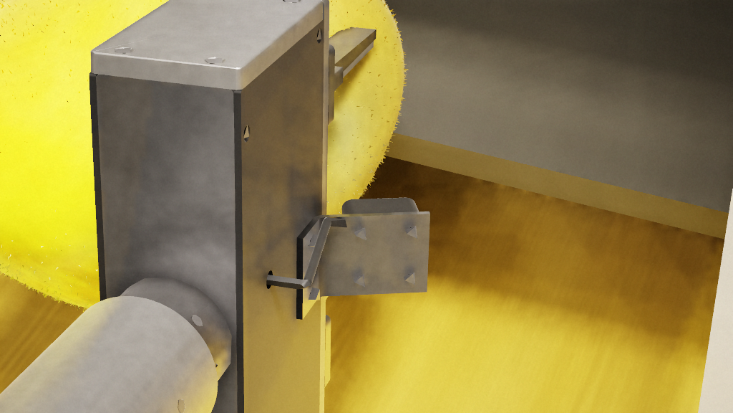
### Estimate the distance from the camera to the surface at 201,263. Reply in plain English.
From the viewpoint of this photo, the surface at 201,263 is 419 millimetres away.

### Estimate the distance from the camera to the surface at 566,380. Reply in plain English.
From the viewpoint of this photo, the surface at 566,380 is 734 millimetres away.

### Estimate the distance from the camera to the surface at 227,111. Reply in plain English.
From the viewpoint of this photo, the surface at 227,111 is 399 millimetres away.

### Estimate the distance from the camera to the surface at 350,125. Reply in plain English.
From the viewpoint of this photo, the surface at 350,125 is 558 millimetres away.

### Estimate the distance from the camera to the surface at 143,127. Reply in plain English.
From the viewpoint of this photo, the surface at 143,127 is 408 millimetres away.

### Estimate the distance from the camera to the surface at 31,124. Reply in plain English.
From the viewpoint of this photo, the surface at 31,124 is 510 millimetres away.

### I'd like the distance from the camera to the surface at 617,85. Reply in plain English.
Relative to the camera, the surface at 617,85 sits at a depth of 702 millimetres.

